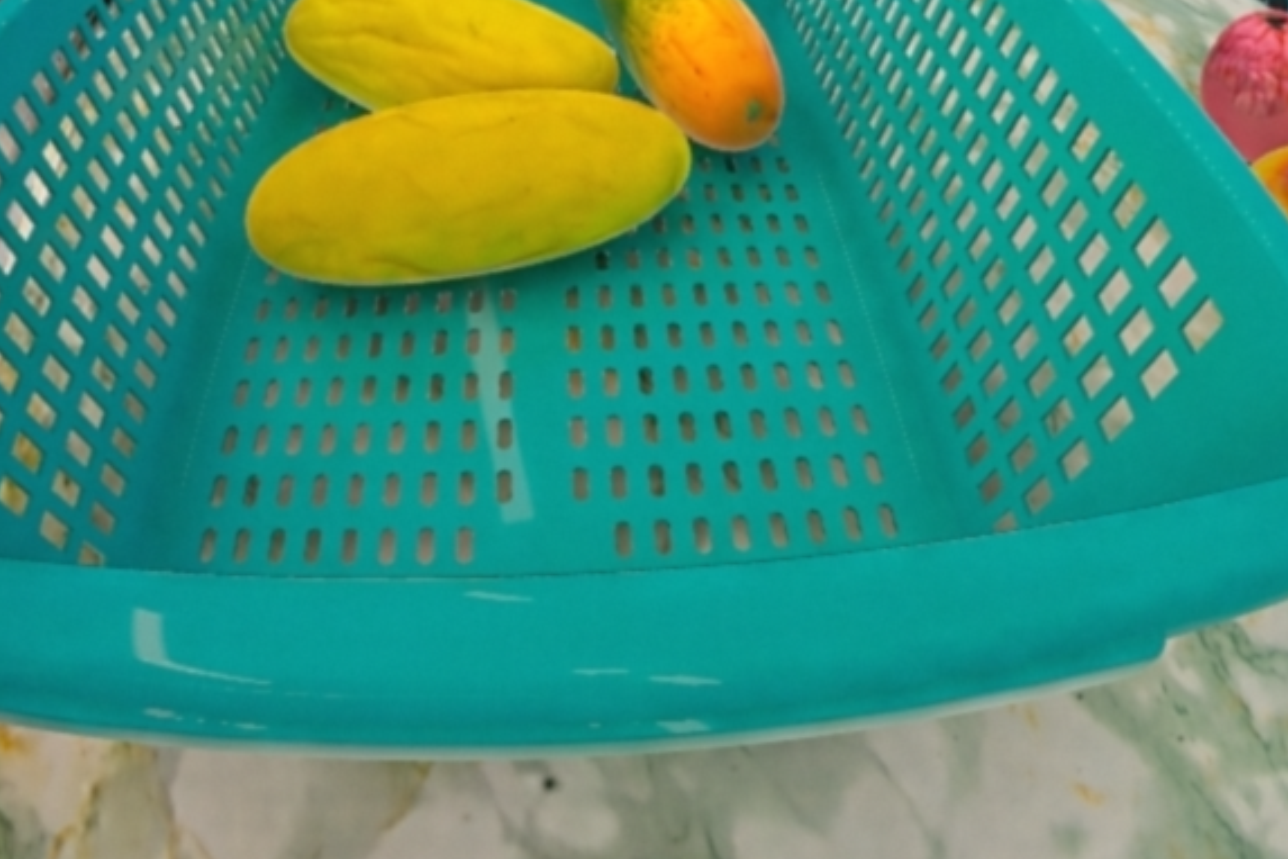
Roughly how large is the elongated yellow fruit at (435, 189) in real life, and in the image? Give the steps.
True span ≈ 12.2 cm
Endpoints: (247, 216), (689, 153)
Apparent span = √((689 − 247)² + (216 − 153)²) = 446 px
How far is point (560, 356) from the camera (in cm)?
22.9
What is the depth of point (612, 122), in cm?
22.9
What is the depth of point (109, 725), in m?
0.07
